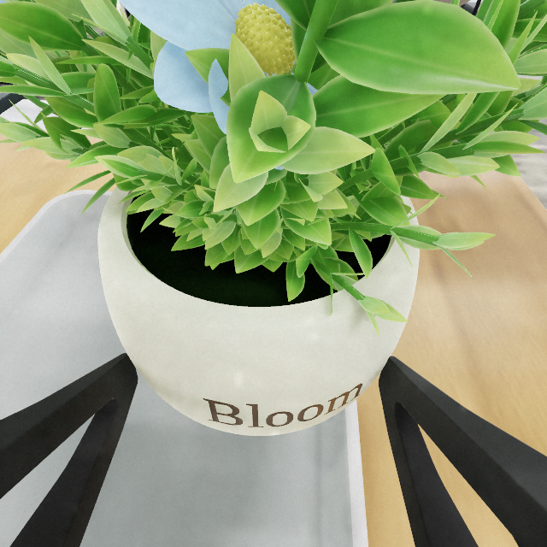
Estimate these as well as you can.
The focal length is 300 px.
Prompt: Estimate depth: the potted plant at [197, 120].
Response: 5.1cm

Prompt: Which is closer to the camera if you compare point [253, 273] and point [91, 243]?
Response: Point [253, 273]

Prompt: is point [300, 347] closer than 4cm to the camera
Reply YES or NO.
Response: NO

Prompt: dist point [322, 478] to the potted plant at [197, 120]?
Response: 17.6cm

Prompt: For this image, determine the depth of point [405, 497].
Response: 8.9cm

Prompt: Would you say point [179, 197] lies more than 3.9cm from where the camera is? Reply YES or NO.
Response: YES

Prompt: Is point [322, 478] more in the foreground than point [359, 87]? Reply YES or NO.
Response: NO

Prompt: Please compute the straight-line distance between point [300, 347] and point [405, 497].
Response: 6.0cm

